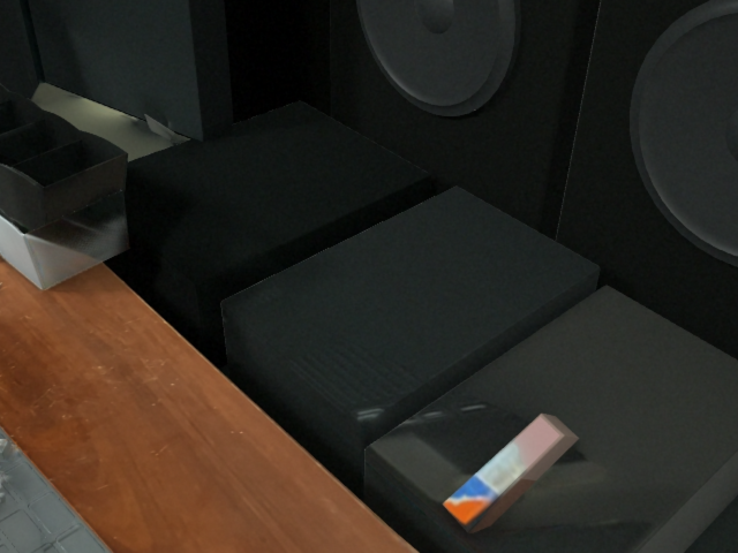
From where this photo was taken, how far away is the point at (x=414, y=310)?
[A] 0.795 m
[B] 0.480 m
A

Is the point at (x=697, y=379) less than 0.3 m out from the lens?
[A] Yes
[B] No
B

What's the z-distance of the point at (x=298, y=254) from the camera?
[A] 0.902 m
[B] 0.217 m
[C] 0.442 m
A

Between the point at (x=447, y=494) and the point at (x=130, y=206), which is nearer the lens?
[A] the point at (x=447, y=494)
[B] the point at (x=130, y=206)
A

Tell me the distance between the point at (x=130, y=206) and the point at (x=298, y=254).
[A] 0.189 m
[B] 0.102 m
A

